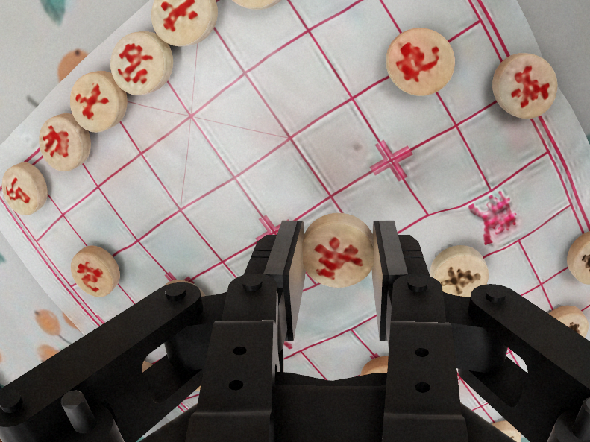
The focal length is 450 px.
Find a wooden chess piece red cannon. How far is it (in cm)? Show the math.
Pixel: (424, 72)
Opposite edges: (385, 61), (454, 61)
Size in the image = 454 - 385 = 69 px
Actual size ≈ 2.5 cm
Depth = focal length · actual size / size in the image = 450 · 2.5 / 69 = 16.3 cm
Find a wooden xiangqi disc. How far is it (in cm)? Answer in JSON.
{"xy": [187, 13], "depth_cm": 15.1}
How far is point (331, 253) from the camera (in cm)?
14.5
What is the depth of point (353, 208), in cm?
18.4
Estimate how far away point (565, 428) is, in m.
0.07
